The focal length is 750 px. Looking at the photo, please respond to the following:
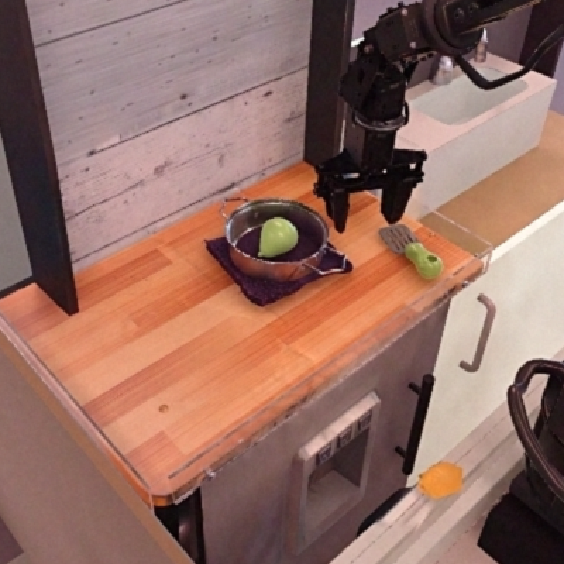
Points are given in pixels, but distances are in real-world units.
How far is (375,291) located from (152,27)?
0.306 metres

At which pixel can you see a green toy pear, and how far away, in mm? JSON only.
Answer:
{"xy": [274, 233], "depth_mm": 690}

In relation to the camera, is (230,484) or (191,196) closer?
(230,484)

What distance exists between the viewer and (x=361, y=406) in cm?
74.2

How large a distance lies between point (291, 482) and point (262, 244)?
0.761 ft

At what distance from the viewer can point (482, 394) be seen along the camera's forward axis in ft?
3.590

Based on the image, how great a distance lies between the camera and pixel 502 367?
1093 millimetres

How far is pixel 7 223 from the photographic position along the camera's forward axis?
1.283 m

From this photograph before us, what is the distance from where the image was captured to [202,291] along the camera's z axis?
68.7 cm

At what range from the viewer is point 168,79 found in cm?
65.1

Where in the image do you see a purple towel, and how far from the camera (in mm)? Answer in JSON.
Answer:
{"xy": [264, 289], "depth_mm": 672}

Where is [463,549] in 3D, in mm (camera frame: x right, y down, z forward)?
(134, 197, 567)

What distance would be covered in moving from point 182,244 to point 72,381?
0.620 ft

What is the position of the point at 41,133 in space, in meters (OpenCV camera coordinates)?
(-0.176, -0.109, 0.536)

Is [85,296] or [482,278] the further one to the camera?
[482,278]

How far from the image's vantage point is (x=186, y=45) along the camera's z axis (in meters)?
0.645

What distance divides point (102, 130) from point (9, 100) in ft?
0.329

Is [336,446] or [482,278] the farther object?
[482,278]

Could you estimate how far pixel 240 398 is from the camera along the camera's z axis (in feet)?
1.964
